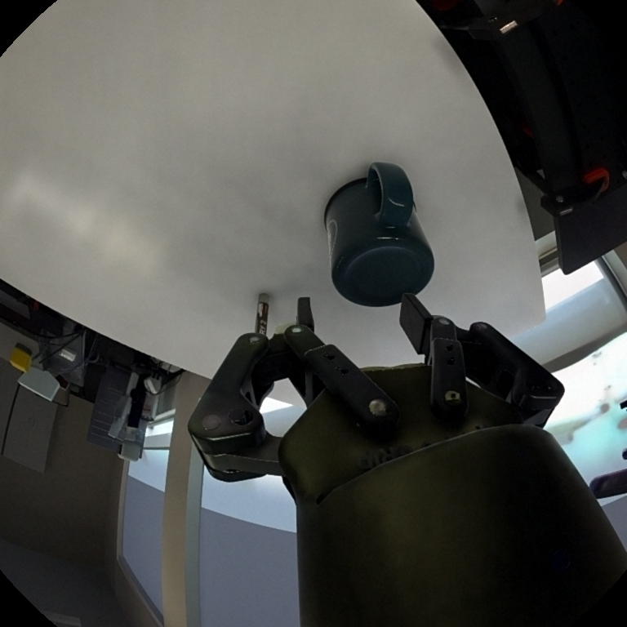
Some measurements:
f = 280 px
- Is the dark blue mug seen at (362, 221) less than 4 inches from the camera? Yes or no?
- no
- Need depth of the spot at pixel (224, 140) from the camera. Report lengths in inches. Answer in a sentence.
- The camera sees the spot at pixel (224, 140) at a depth of 9 inches.
- Between the spot at pixel (300, 74) and the spot at pixel (251, 124), what's closest to the camera? Answer in a sentence.
- Of the spot at pixel (300, 74) and the spot at pixel (251, 124), the camera is closer to the spot at pixel (300, 74).
- The spot at pixel (189, 108) or the spot at pixel (211, 205): which one is farther away from the camera? Answer in a sentence.
- Looking at the spot at pixel (189, 108) and the spot at pixel (211, 205), the one further back is the spot at pixel (211, 205).
- What's the camera depth reading for the spot at pixel (60, 383), in inches? Answer in a sentence.
- The depth at the spot at pixel (60, 383) is 39 inches.
- Depth of the spot at pixel (170, 215) from the viewer, in inches? Answer in a sentence.
- The spot at pixel (170, 215) is at a depth of 11 inches.
- Please determine how far apart the dark blue mug seen at (362, 221) and the spot at pixel (170, 215) are. Report lengths in inches. Answer in a sentence.
- Measured point to point, the dark blue mug seen at (362, 221) and the spot at pixel (170, 215) are 9 inches apart.
